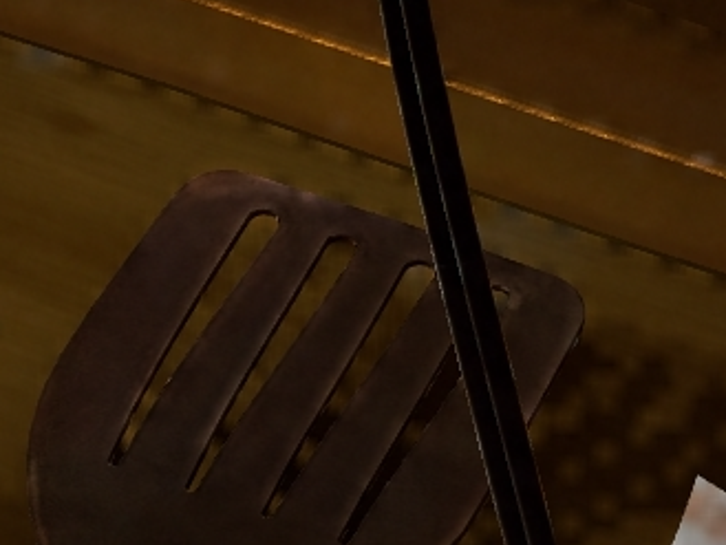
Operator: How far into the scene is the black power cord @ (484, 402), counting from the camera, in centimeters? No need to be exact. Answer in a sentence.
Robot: The distance between the lens and the black power cord @ (484, 402) is 65 centimeters.
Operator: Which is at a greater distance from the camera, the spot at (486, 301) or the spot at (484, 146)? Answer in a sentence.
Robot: Of the two, the spot at (486, 301) and the spot at (484, 146), the farther is the spot at (484, 146).
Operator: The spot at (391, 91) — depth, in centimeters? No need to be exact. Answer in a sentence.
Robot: The spot at (391, 91) lies at roughly 94 centimeters from the camera.
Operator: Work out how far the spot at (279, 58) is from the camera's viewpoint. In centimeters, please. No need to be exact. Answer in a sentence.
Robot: Relative to the camera, the spot at (279, 58) sits at a depth of 95 centimeters.
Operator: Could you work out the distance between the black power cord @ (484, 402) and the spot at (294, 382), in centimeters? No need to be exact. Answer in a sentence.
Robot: The black power cord @ (484, 402) and the spot at (294, 382) sit about 20 centimeters from each other.
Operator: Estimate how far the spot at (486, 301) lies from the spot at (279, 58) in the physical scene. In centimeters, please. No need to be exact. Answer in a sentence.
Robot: The distance of the spot at (279, 58) from the spot at (486, 301) is about 31 centimeters.
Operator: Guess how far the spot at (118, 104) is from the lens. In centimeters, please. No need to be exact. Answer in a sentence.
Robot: Relative to the camera, the spot at (118, 104) sits at a depth of 96 centimeters.
